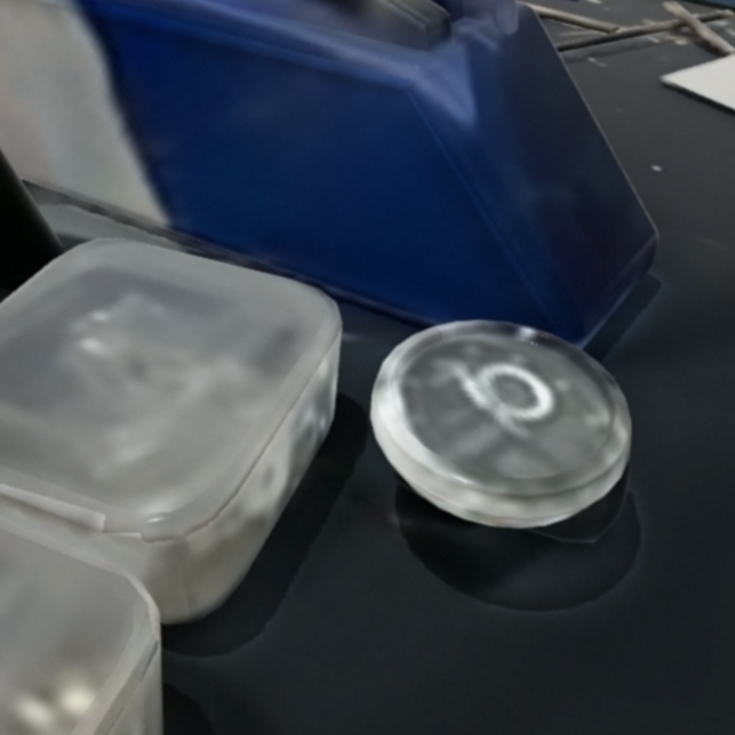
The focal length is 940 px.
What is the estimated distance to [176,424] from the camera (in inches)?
6.60

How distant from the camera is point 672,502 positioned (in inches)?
7.58

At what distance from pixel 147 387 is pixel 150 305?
0.091ft

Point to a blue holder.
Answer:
(279,97)

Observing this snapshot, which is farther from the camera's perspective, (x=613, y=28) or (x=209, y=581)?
(x=613, y=28)

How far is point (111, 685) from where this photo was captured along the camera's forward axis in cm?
12.6

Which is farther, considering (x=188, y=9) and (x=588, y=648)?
(x=188, y=9)

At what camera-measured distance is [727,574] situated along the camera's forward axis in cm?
17.7

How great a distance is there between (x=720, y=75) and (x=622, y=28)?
0.07 m

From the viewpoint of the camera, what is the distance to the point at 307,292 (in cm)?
20.1

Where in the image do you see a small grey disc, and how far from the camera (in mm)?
(550, 457), 165 mm

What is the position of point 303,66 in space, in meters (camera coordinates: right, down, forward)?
(-0.014, -0.068, 0.217)

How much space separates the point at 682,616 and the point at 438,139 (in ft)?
0.37

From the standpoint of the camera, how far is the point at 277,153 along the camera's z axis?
0.24m

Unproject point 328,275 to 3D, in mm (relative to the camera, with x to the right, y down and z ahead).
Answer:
(-10, -24, 250)

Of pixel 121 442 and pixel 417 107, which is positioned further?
pixel 417 107

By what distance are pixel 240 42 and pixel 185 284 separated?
62mm

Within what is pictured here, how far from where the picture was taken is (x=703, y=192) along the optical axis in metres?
0.30

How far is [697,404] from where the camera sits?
21.8cm
